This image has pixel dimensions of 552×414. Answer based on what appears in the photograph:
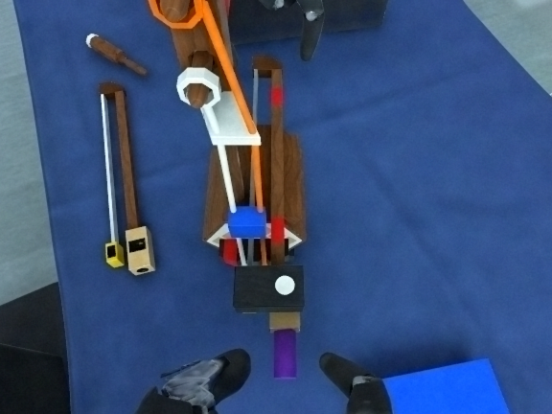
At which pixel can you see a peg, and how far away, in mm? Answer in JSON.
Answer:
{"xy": [98, 47], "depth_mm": 454}

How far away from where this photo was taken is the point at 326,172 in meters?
0.386

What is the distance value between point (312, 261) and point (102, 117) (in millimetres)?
283

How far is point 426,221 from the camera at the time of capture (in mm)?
359

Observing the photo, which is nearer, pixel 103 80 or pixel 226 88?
pixel 226 88

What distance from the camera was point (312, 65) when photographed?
459mm

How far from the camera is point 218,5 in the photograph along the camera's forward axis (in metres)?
0.134

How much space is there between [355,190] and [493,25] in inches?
65.53

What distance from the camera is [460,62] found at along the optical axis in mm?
461

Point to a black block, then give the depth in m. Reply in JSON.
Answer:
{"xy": [252, 285], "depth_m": 0.211}

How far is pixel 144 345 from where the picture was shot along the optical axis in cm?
31.0

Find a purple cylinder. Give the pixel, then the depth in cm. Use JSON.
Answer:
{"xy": [281, 361], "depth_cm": 20.9}

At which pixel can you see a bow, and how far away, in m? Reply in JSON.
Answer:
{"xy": [141, 259], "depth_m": 0.327}

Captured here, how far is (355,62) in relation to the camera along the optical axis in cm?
46.1

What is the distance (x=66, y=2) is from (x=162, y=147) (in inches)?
11.36

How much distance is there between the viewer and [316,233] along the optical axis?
1.163 feet

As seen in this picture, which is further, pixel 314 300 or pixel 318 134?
pixel 318 134

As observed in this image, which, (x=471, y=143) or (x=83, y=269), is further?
(x=471, y=143)

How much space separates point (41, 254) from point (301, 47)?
1092mm

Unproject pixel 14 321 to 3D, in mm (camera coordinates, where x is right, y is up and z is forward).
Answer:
(-612, -269, 900)

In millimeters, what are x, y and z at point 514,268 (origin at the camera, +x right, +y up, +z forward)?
(222, -58, 336)
